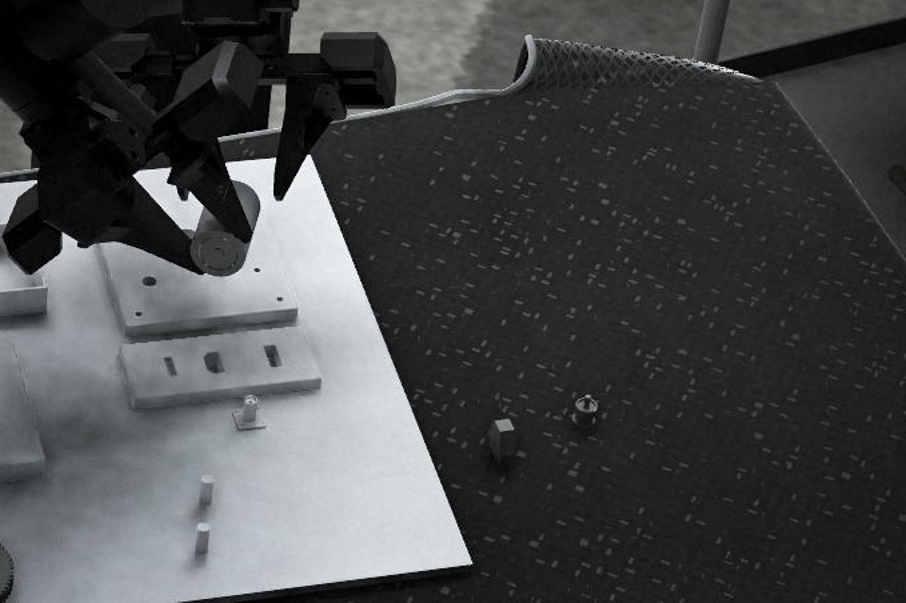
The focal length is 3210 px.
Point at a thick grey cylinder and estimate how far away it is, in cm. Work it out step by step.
Position in the image: (223, 250)
Opposite edges: (194, 232), (241, 267)
Size in pixels = sqrt((241 - 194)**2 + (267 - 232)**2) = 59 px
True size ~ 3.5 cm
Distance = focal length * true size / size in pixels = 3210 * 3.5 / 59 = 190.4 cm
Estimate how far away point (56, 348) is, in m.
1.97
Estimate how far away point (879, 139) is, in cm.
334.4
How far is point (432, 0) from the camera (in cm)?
365.6
